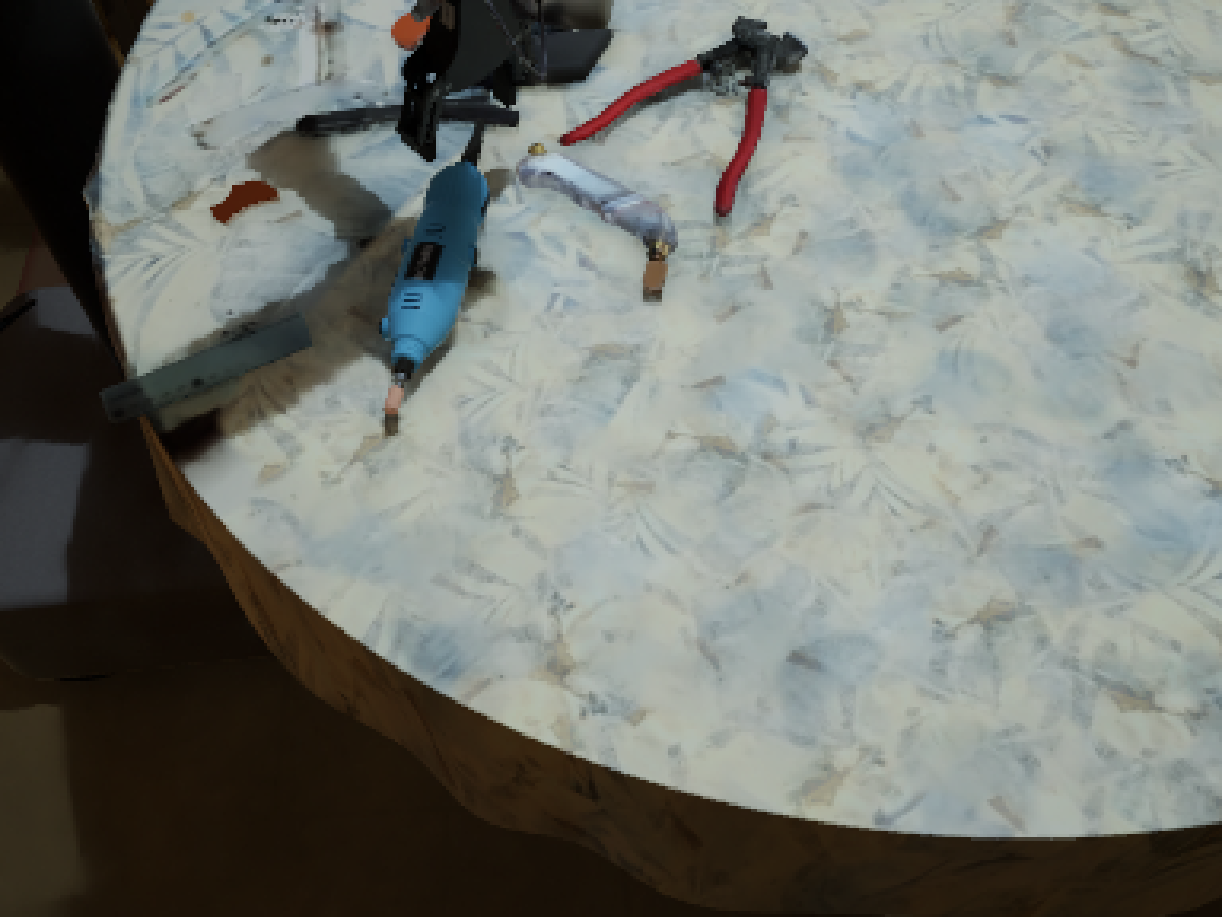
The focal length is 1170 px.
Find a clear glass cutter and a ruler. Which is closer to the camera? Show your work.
Clear glass cutter: at (577, 176), depth ≈ 82.7 cm
Ruler: at (176, 390), depth ≈ 74.9 cm
Comparison: 74.9 < 82.7
Closer: ruler
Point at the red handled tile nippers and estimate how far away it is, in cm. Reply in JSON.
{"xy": [746, 46], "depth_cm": 89.8}
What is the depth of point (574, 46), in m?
0.907
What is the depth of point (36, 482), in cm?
134.8
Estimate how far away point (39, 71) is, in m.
0.936
